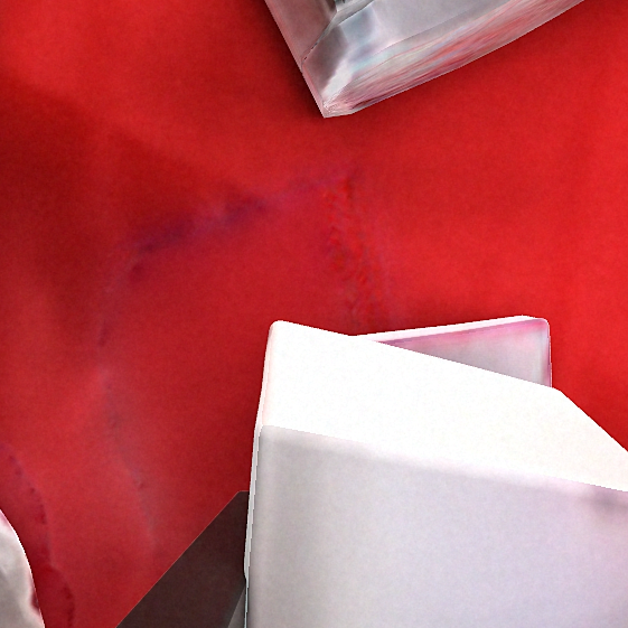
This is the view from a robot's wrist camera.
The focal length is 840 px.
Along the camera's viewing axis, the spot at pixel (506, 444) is 96 mm out.
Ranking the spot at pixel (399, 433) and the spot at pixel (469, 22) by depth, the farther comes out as the spot at pixel (469, 22).
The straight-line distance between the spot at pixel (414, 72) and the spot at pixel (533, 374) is 71 mm.
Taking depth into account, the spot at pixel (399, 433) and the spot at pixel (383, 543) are 12 mm apart.
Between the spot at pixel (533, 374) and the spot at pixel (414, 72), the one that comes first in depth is the spot at pixel (533, 374).
